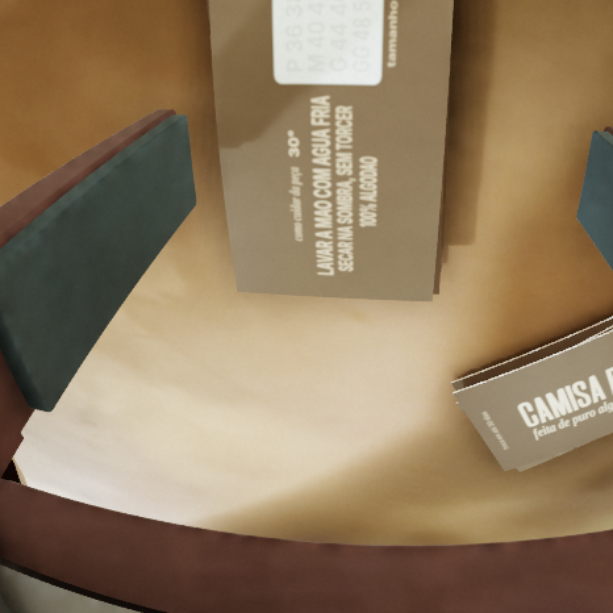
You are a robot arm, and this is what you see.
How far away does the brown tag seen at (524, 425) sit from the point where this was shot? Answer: 15.8 centimeters
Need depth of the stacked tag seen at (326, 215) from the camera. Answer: 11.4 centimeters
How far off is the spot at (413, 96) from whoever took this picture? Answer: 9.4 centimeters
